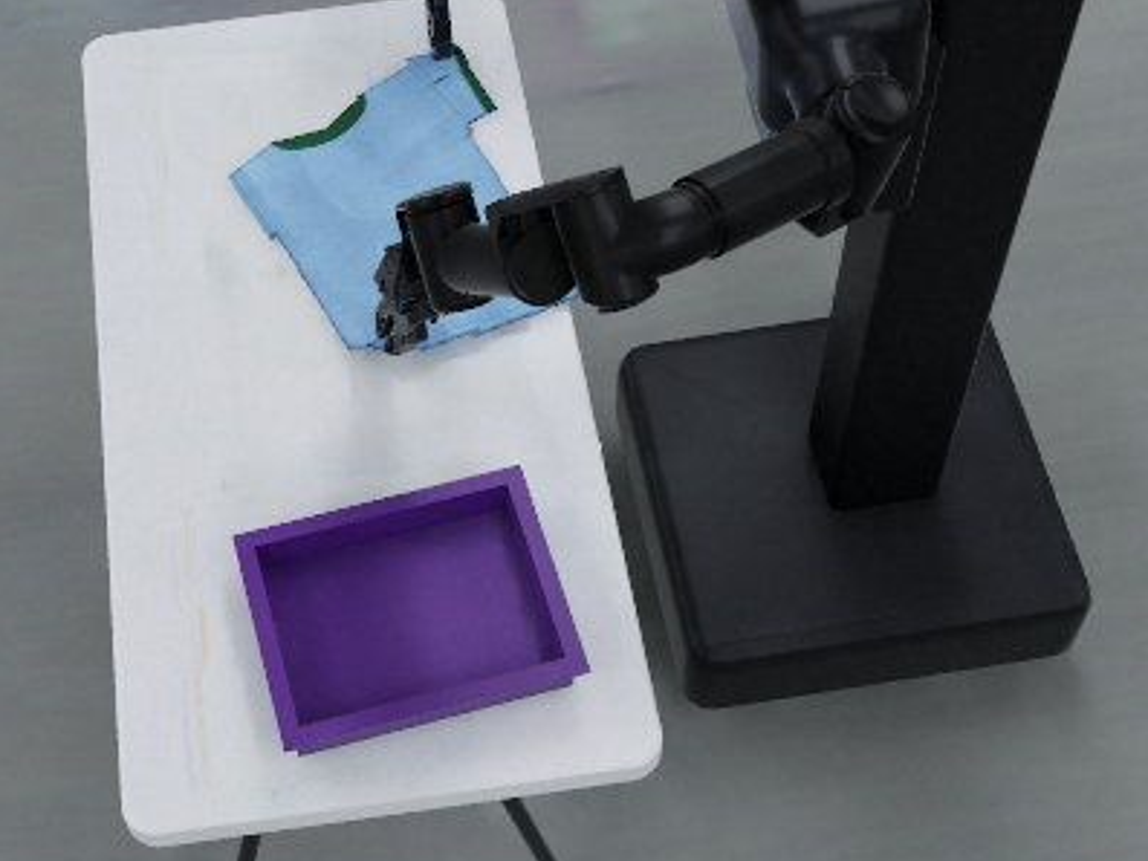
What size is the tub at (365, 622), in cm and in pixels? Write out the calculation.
True size ≈ 34.2 cm
Opposite edges: (260, 647), (557, 573)
Size in pixels = √((557 - 260)² + (647 - 573)²) = 306 px
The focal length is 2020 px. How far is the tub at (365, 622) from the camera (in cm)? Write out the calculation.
Depth = focal length · true size / size in pixels = 2020 · 34.2 / 306 = 225.8 cm
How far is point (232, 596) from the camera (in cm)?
234.4
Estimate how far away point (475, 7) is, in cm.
285.5
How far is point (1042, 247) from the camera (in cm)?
352.9
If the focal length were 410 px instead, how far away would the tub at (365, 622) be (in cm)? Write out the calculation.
Depth = focal length · true size / size in pixels = 410 · 34.2 / 306 = 45.8 cm
